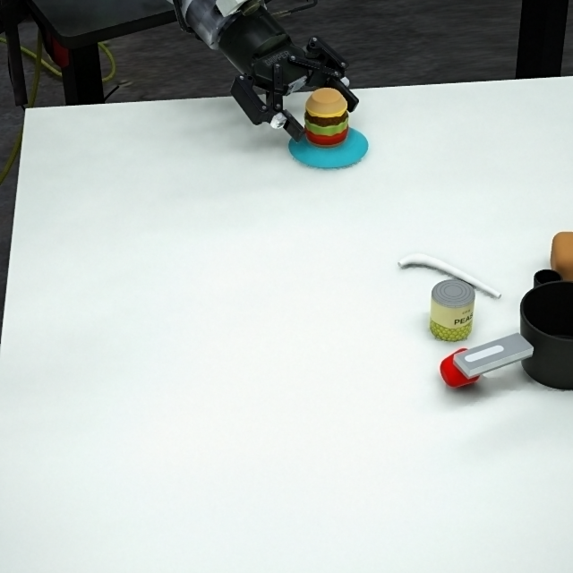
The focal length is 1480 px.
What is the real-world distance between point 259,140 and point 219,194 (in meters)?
0.12

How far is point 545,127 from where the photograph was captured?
71.59 inches

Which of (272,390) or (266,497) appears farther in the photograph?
(272,390)

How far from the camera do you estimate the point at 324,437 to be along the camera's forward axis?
1.41 meters

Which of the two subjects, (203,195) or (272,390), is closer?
(272,390)

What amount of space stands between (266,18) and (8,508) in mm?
712

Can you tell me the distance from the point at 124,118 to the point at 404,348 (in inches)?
21.55

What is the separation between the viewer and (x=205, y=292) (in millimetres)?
1583

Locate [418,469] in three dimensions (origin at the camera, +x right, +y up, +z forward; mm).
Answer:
(123, -170, 1374)

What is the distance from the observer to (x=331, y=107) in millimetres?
1735

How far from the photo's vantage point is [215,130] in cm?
182.9

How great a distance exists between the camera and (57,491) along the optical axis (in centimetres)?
136.2

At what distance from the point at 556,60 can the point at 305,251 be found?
1361mm

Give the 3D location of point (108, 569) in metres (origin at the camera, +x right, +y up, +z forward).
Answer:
(-0.155, -0.246, 1.289)

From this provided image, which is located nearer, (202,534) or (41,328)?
(202,534)

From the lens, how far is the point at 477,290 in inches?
62.05

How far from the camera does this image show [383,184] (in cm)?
173.1

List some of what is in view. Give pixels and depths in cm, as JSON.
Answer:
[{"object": "toy burger", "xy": [331, 117], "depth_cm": 173.8}, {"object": "white curved rod", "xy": [438, 263], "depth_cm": 159.9}, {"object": "blue dish", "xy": [312, 156], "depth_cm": 176.1}, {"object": "black pot", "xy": [551, 315], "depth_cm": 149.6}, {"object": "can", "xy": [453, 328], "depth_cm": 149.7}]
